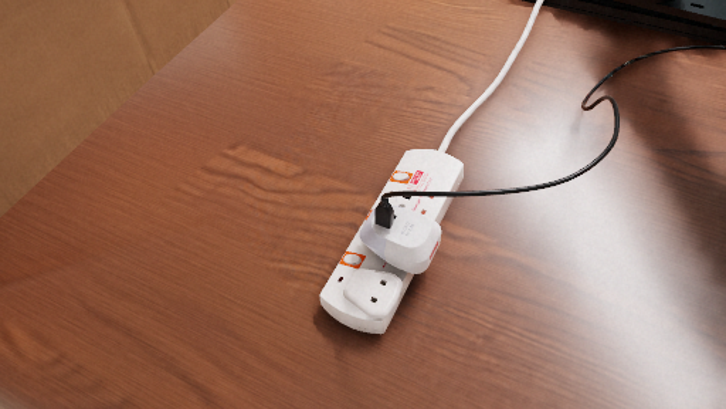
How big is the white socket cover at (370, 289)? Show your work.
Real size: about 4.6 cm
Endpoints: (350, 279), (396, 302)
Apparent size = sqrt((396 - 350)^2 + (302 - 279)^2) = 51 px
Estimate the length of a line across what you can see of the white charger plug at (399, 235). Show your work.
Real size: about 6.8 cm
Endpoints: (367, 219), (435, 253)
Apparent size = sqrt((435 - 367)^2 + (253 - 219)^2) = 76 px
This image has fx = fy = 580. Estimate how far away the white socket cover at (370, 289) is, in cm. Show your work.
Distance from the camera = focal length * real size / apparent size = 580 * 4.6 / 51 = 52.3 cm
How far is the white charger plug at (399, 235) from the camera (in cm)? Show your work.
Distance from the camera = focal length * real size / apparent size = 580 * 6.8 / 76 = 51.9 cm
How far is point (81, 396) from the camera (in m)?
0.504
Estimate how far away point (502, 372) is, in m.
0.490
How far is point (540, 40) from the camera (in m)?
0.748
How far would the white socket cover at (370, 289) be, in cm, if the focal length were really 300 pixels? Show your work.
Distance from the camera = focal length * real size / apparent size = 300 * 4.6 / 51 = 27.1 cm
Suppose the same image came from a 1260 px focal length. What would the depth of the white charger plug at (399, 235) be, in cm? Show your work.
Distance from the camera = focal length * real size / apparent size = 1260 * 6.8 / 76 = 112.7 cm
